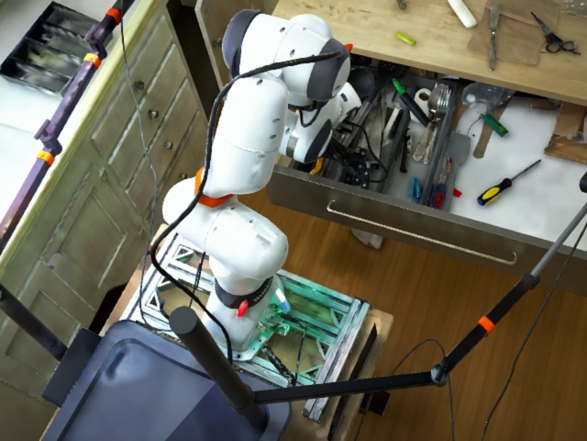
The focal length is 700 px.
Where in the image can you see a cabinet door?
(93,247)

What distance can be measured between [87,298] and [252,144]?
1.145 meters

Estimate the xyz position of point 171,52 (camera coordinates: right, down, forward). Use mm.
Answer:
(-374, -515, 2137)

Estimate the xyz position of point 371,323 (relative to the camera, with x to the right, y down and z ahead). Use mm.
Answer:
(172, 227, 1542)

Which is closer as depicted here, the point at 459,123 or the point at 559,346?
the point at 459,123

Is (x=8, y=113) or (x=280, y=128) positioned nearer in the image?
(x=280, y=128)

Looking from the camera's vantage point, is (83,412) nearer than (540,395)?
Yes

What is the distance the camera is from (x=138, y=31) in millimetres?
1876

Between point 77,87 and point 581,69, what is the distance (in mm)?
1137

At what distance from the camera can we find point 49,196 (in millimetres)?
1692

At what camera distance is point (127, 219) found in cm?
216.0

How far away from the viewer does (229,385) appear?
3.342ft

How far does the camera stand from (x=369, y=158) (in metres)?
1.806

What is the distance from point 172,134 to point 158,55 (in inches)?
12.47

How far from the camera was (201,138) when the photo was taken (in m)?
2.534

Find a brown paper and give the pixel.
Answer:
[522,39]

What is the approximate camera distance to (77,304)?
2.013 meters

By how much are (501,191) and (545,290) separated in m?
0.771

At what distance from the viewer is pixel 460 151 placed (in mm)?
1793
